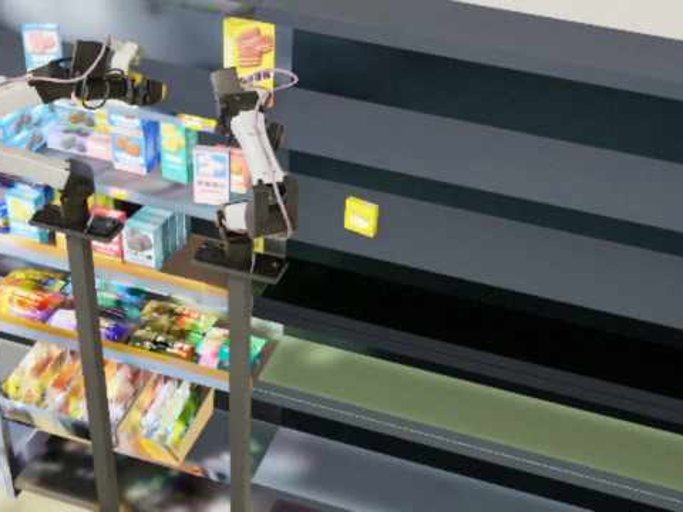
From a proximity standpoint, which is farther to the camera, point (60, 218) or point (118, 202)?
point (118, 202)

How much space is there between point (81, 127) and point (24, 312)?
0.62m

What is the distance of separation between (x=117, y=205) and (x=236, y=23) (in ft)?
2.57

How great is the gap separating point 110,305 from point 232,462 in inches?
25.72

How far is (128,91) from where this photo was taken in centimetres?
214.1

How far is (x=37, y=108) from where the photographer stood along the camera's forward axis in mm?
2600

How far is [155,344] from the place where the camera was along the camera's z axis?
2756 mm

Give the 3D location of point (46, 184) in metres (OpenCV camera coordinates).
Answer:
(-0.674, -0.164, 2.180)

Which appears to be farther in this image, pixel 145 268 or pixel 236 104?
pixel 145 268

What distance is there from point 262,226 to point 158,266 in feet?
2.78

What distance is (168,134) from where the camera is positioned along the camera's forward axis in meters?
2.42

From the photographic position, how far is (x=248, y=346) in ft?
7.65

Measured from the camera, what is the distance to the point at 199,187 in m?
2.39

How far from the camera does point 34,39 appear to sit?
2.33 metres

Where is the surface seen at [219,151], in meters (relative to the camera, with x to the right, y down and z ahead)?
(-0.299, -0.256, 2.329)

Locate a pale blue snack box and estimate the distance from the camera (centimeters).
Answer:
[168, 214], 262.3 centimeters

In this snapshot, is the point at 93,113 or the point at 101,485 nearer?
the point at 93,113

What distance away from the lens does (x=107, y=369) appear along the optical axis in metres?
3.06
